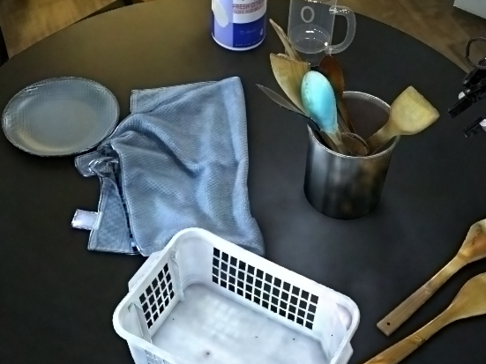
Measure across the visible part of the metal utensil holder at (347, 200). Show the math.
Physical span: about 12.9 cm
Edge pixels: (305, 170), (385, 179)
Apparent span = sqrt((385 - 305)^2 + (179 - 170)^2) = 81 px
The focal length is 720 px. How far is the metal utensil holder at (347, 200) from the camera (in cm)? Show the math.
Distance from the camera = focal length * physical span / apparent span = 720 * 12.9 / 81 = 114.7 cm
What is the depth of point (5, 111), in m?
1.264
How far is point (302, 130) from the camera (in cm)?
130.9
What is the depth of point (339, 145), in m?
1.080
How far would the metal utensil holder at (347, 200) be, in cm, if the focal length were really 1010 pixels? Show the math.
Distance from the camera = focal length * physical span / apparent span = 1010 * 12.9 / 81 = 160.9 cm
